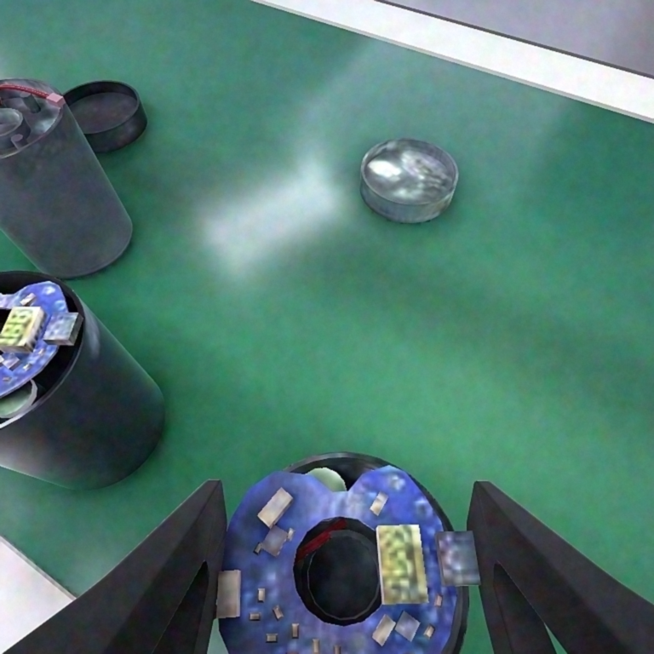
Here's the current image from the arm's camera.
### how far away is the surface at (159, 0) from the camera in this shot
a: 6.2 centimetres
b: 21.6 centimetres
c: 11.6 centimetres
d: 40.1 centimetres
d: 40.1 centimetres

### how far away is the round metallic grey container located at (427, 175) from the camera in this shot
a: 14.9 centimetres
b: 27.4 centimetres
b: 27.4 centimetres

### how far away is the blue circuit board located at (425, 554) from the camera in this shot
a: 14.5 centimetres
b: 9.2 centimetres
b: 9.2 centimetres

